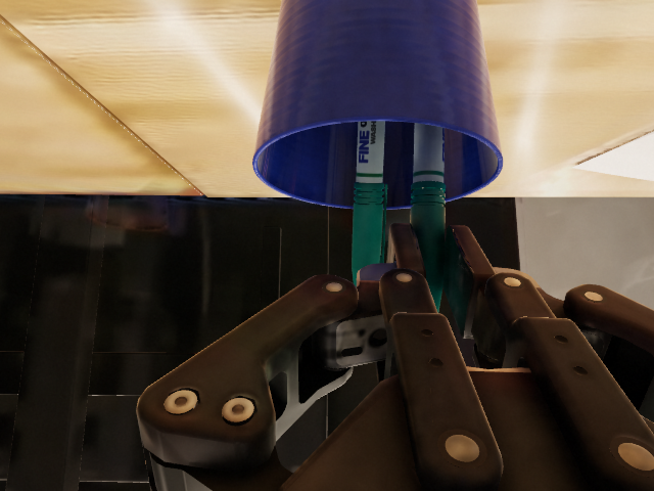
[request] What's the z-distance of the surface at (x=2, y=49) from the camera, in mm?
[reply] It's 263 millimeters away.
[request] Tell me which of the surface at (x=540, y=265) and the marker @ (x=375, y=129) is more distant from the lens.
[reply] The surface at (x=540, y=265) sits farther back.
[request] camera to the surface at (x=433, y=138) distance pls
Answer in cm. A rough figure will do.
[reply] Maybe 16 centimeters.
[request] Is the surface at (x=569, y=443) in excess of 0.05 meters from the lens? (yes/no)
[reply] Yes.
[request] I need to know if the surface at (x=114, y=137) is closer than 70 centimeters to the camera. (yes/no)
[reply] Yes.
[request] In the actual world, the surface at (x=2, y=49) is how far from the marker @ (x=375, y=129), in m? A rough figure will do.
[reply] They're about 0.22 meters apart.
